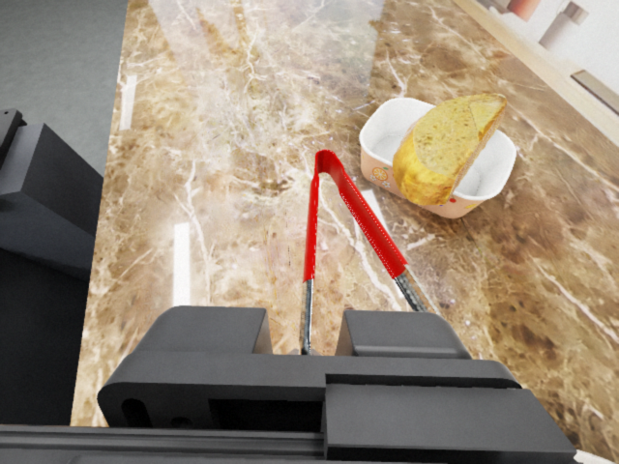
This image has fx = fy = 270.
what is distance of the bread slice to the camera
Give it in cm.
Answer: 27.9
Measured side to side, is the bread slice larger than 3.5cm? (Y/N)
Answer: Y
